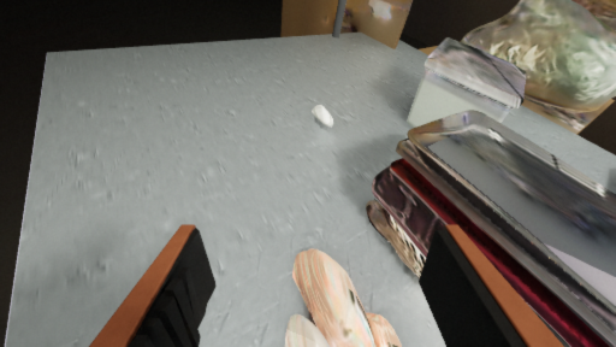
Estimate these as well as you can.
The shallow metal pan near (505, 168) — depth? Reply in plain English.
Seen from the camera, the shallow metal pan near (505, 168) lies at a depth of 0.368 meters.
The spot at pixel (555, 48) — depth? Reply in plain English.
Seen from the camera, the spot at pixel (555, 48) lies at a depth of 0.806 meters.
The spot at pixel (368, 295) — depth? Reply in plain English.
Seen from the camera, the spot at pixel (368, 295) lies at a depth of 0.359 meters.
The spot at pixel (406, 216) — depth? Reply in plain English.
Seen from the camera, the spot at pixel (406, 216) lies at a depth of 0.367 meters.
